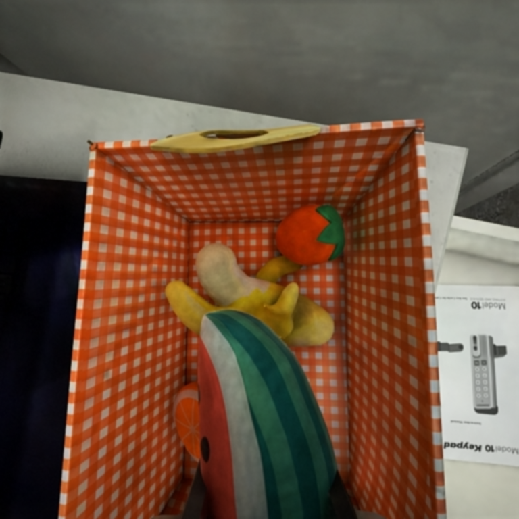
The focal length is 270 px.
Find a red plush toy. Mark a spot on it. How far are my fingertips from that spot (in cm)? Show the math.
Where the fingertips would meet: at (266, 474), depth ≈ 11.8 cm
Red plush toy: at (324, 230), depth ≈ 17.8 cm
Ahead = object depth - fingertip depth = 17.8 - 11.8 = 6.0 cm
Right of the fingertips ≈ 4.0 cm
Down from the fingertips ≈ -11.4 cm
Straight-line distance = sqrt(ahead^2 + right^2 + down^2) = sqrt(6.0^2 + 4.0^2 + (-11.4)^2) = 13.5 cm
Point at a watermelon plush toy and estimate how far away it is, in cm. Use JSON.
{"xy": [254, 384], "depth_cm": 9.7}
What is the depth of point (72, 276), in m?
0.24
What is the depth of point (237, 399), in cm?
9.5
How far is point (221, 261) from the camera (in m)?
0.18
